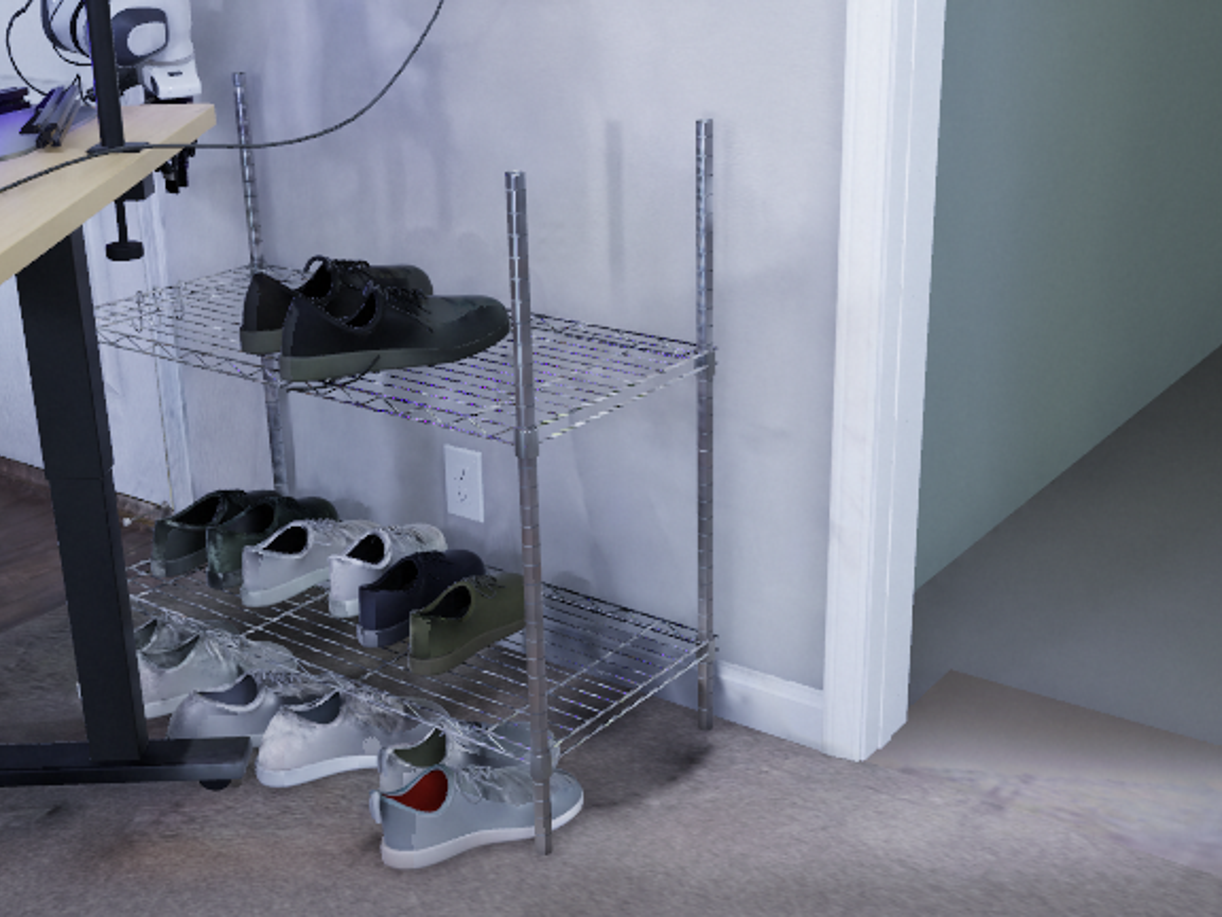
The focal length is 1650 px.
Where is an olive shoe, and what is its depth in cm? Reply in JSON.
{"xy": [446, 629], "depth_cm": 227.2}
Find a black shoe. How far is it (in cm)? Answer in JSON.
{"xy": [329, 344], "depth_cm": 210.9}
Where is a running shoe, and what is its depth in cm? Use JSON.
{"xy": [427, 822], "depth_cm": 209.5}
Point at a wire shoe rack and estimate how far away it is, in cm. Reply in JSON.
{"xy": [705, 673], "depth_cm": 239.2}
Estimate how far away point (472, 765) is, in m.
2.236
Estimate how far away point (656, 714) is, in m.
2.476
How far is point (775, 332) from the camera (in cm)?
221.9
